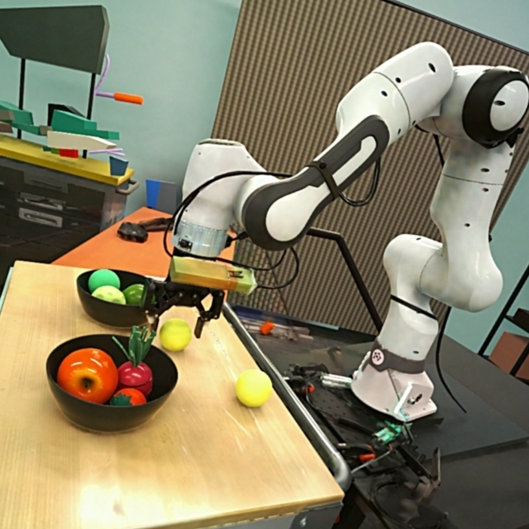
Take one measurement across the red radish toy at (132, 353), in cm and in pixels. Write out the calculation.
Physical span ≈ 8.3 cm
Edge pixels: (130, 385), (134, 325)
Span in pixels = √((134 − 130)² + (385 − 325)²) = 60 px
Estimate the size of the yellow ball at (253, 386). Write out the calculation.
Physical span ≈ 5.7 cm
Edge pixels: (253, 369), (253, 406)
Span in pixels = 406 − 369 = 37 px
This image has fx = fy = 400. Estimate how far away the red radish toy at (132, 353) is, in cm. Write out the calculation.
Depth = focal length × physical span / span in pixels = 400 × 8.3 / 60 = 55.3 cm
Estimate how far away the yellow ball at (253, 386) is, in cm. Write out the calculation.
Depth = focal length × physical span / span in pixels = 400 × 5.7 / 37 = 61.6 cm
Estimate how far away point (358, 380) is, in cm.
95.8
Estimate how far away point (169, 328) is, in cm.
71.0
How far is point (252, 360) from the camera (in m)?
0.785
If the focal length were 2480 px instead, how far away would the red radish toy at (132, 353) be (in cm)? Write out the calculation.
Depth = focal length × physical span / span in pixels = 2480 × 8.3 / 60 = 343.1 cm
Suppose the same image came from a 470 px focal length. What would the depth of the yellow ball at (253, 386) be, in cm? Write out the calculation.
Depth = focal length × physical span / span in pixels = 470 × 5.7 / 37 = 72.4 cm
